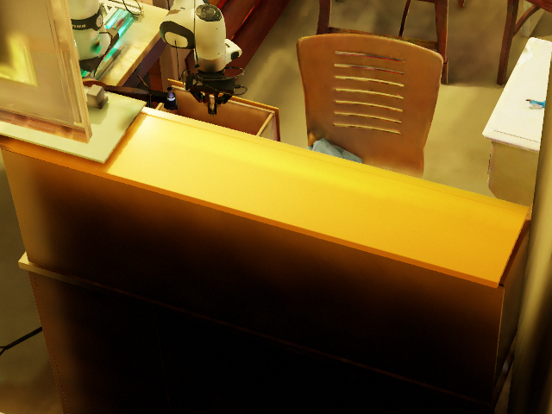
[request] I want to know how far the dining chair at (502, 70) is from the camera. (Unit: m)
[reply] approx. 5.25 metres
[request] For this image, is the camera closer to the spot at (62, 143) or not, when compared with the wooden chair at (389, 154)?
[reply] yes
[request] Distance between the spot at (143, 227) and the wooden chair at (389, 154) please
(Unit: m)
[reply] approx. 1.20 metres
[request] Would you say the spot at (81, 376) sits under 7 metres away from the camera?
[reply] yes
